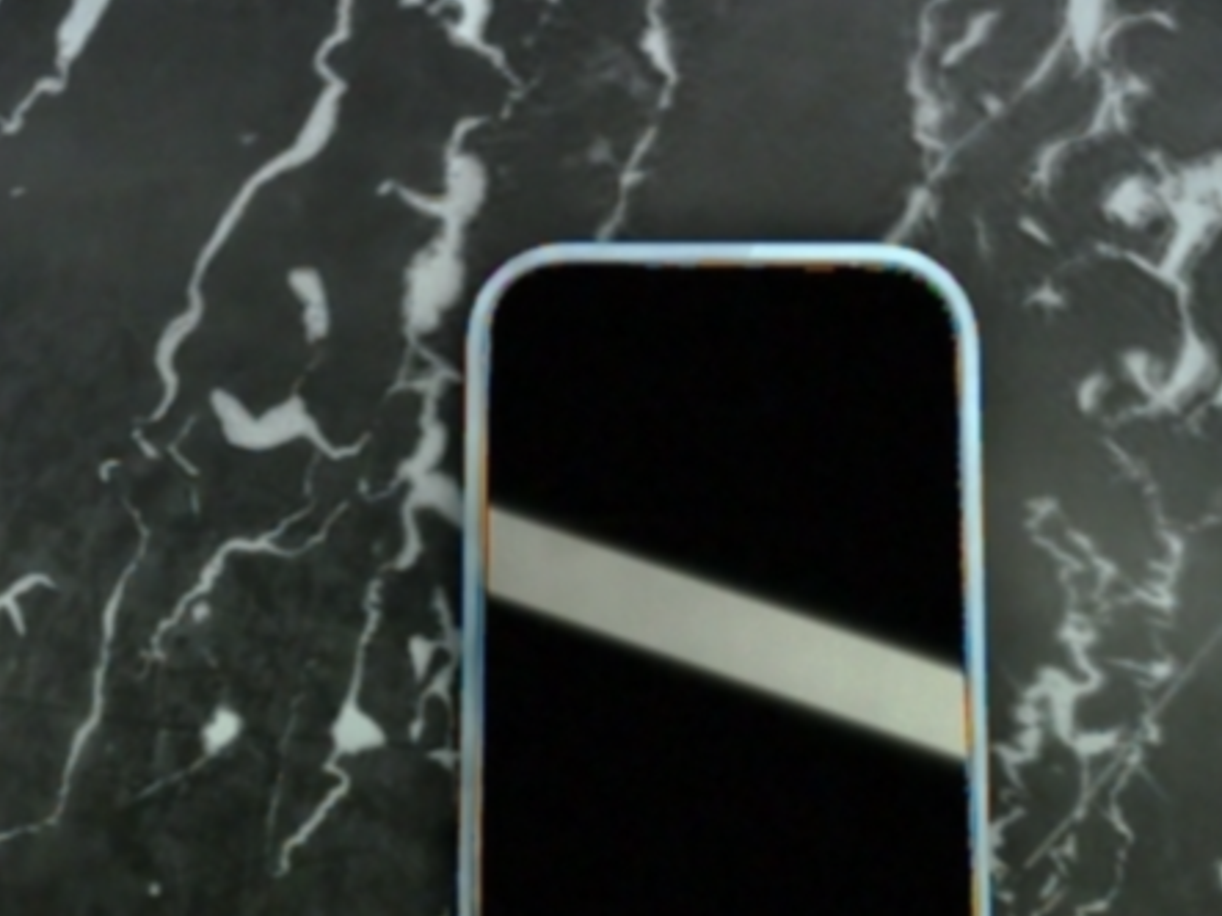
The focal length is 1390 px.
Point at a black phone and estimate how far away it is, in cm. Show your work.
Location: (635, 801)
Edges: (477, 664), (970, 664)
Span in the image = 970 - 477 = 493 px
True span ≈ 7.0 cm
Depth = focal length × true span / span in the image = 1390 × 7.0 / 493 = 19.7 cm
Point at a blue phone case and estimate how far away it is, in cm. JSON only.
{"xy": [528, 257], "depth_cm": 20.5}
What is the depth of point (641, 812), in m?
0.194
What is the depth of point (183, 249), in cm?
22.1
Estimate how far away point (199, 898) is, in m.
0.213
